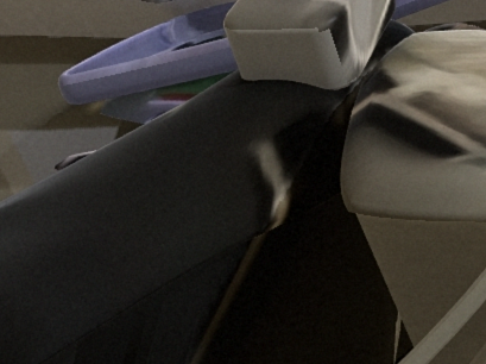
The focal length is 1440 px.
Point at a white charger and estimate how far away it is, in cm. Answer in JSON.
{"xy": [271, 27], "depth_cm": 33.1}
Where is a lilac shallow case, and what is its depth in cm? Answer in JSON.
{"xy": [137, 62], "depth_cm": 42.3}
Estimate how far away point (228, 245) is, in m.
0.31
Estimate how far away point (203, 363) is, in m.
0.33
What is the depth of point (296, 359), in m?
0.34
